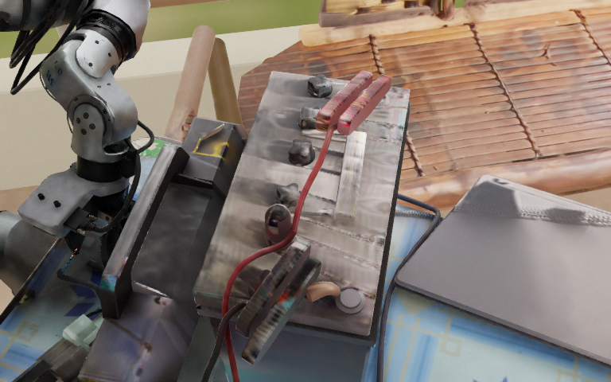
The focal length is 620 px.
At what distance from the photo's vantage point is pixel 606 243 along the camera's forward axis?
0.730 meters

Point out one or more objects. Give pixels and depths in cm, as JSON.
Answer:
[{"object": "red clamp", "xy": [359, 105], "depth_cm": 52.1}, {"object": "black clamp", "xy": [282, 278], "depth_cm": 44.3}, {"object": "grey laptop", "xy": [518, 274], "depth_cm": 70.1}]

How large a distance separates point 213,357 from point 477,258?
0.379 m

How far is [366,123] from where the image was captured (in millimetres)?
568

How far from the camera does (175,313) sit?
0.509 metres

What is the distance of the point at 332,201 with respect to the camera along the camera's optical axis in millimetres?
516

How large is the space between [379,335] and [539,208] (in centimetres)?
26.3

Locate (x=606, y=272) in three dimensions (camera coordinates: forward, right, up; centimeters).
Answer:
(70.3, 33.9, -9.2)

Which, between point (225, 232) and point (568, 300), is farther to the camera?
point (568, 300)

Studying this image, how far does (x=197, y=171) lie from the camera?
0.595 metres

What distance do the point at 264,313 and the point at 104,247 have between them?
30.9cm

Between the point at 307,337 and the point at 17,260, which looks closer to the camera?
the point at 307,337

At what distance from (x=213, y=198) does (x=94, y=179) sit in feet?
0.478

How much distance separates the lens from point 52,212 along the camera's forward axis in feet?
1.991

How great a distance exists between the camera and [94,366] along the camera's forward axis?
0.473 meters

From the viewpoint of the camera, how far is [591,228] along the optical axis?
0.744 meters

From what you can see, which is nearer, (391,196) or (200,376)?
(391,196)

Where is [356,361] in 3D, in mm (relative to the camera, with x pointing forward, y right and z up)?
(506, 42, -138)
